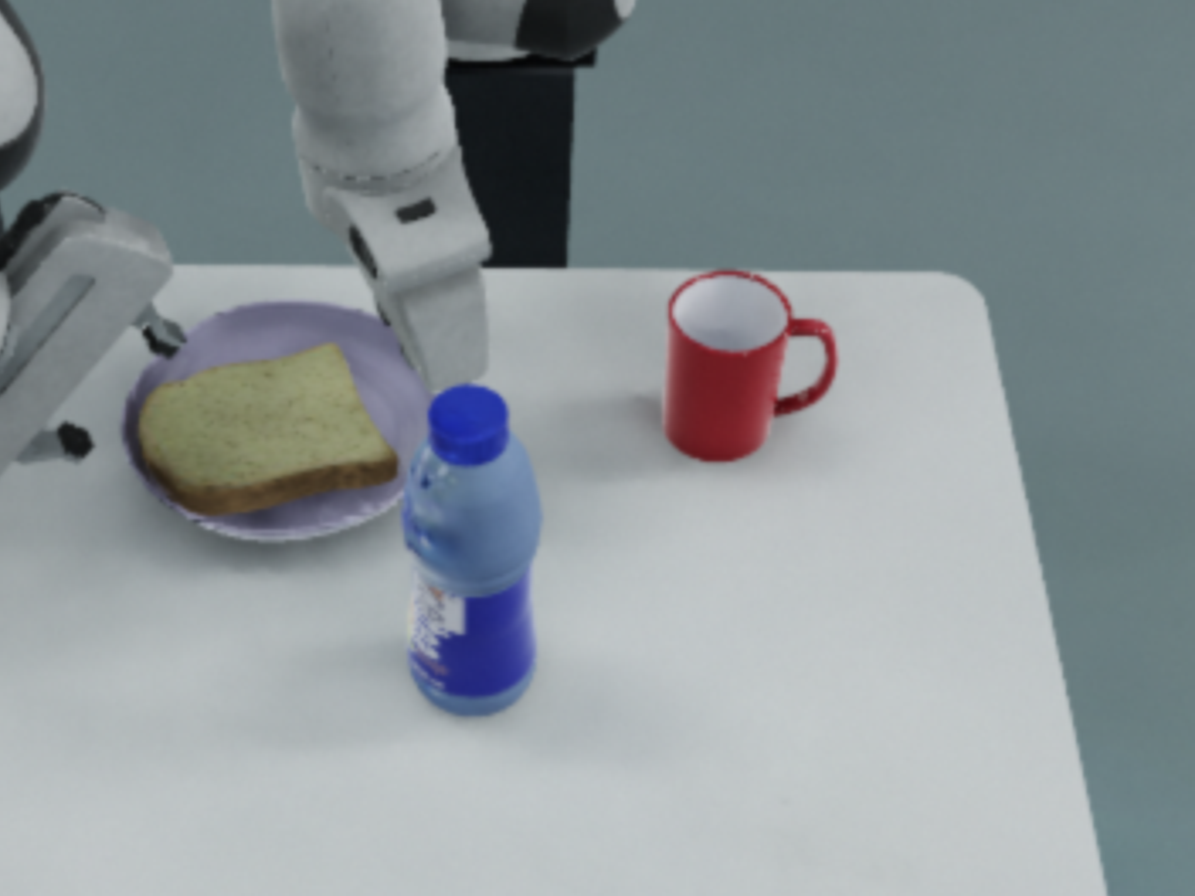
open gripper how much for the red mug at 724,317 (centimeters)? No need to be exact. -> about 10 cm
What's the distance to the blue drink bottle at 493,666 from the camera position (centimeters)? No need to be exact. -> about 109 cm
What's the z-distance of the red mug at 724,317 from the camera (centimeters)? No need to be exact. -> about 125 cm
